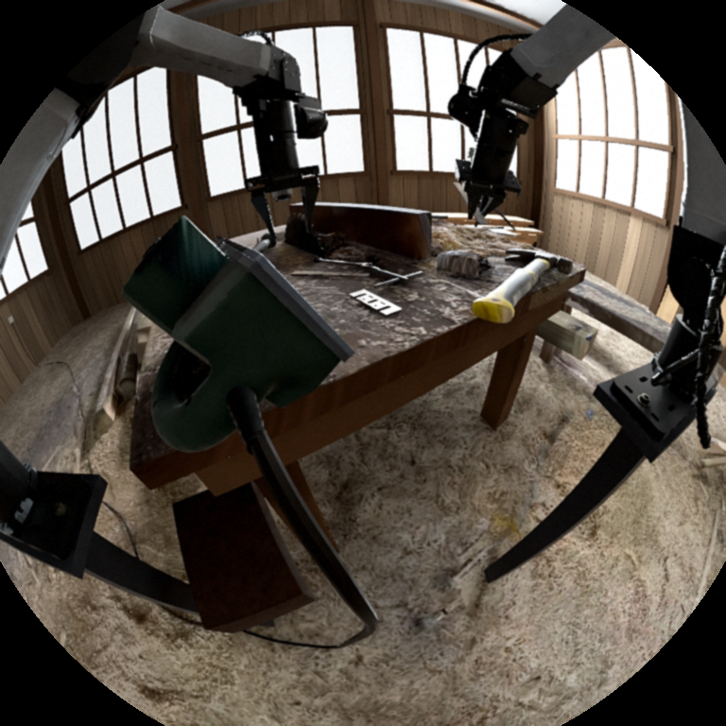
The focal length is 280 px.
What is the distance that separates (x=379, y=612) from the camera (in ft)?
1.705

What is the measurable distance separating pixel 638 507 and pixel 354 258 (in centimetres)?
123.5

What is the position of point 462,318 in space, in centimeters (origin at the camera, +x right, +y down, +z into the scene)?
(11.6, -5.2, 31.5)

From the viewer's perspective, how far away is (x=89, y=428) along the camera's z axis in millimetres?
1142

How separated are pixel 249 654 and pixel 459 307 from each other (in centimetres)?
91.8

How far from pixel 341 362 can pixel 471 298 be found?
21.2 cm

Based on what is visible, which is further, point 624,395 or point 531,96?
point 531,96

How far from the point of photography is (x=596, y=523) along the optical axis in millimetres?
596

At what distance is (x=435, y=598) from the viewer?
1.753 feet

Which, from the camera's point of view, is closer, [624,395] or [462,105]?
[624,395]

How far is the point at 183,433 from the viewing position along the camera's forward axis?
0.439 feet

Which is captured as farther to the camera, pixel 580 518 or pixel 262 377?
pixel 580 518

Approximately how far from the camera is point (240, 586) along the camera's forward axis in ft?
0.689

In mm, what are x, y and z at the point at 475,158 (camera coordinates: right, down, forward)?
(164, -300, 320)

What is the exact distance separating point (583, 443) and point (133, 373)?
2187 mm

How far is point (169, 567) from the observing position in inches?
23.66

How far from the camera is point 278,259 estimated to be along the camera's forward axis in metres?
0.588
